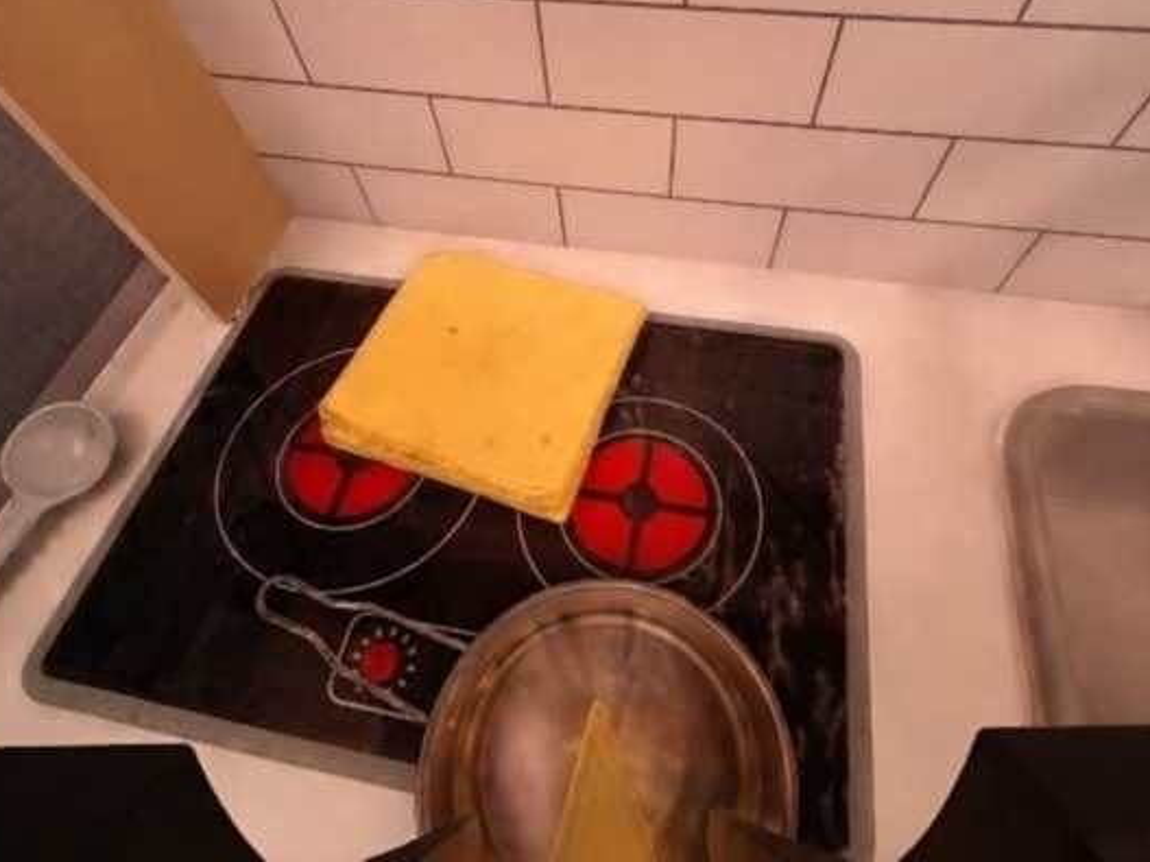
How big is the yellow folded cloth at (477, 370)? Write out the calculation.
True size ≈ 10.9 cm
Opposite edges: (368, 333), (604, 414)
Size in pixels = √((604 − 368)² + (414 − 333)²) = 250 px
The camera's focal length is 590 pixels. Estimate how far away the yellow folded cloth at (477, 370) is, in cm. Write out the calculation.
Depth = focal length × true size ÷ size in pixels = 590 × 10.9 ÷ 250 = 25.7 cm
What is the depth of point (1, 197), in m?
0.284
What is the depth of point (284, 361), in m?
0.257
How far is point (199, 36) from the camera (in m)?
0.229
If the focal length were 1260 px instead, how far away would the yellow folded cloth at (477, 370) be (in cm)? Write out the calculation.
Depth = focal length × true size ÷ size in pixels = 1260 × 10.9 ÷ 250 = 54.9 cm
